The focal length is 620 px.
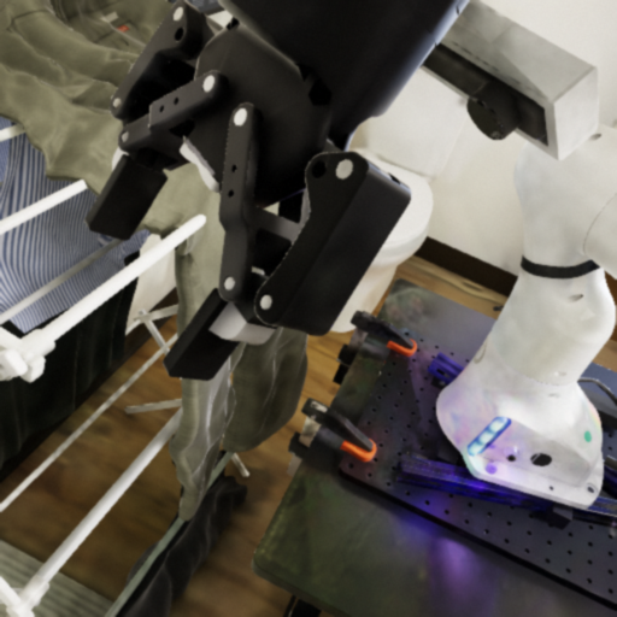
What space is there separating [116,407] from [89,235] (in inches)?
38.00

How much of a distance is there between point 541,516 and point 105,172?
0.65 metres

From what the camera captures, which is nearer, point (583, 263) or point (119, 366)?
point (583, 263)

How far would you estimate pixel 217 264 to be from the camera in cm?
62.3

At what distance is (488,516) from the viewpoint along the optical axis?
75.4cm

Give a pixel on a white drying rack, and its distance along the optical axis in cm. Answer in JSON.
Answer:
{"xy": [16, 364], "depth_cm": 40.2}

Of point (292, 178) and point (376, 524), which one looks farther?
point (376, 524)

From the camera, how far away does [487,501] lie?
77.0 centimetres

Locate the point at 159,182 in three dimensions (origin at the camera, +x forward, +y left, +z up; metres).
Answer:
(0.281, 0.067, 0.057)

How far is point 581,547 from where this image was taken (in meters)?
0.75

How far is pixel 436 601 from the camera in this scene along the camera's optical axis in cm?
67.0

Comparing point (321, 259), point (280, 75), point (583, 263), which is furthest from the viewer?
point (583, 263)

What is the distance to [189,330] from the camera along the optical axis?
0.721 feet

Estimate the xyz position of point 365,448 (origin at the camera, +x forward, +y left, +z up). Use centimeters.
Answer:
(77.3, -7.1, -17.5)

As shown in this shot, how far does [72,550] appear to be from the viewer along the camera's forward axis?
67.5 centimetres

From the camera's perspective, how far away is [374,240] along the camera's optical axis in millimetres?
198

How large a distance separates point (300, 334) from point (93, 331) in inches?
16.81

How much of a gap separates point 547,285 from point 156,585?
35.30 inches
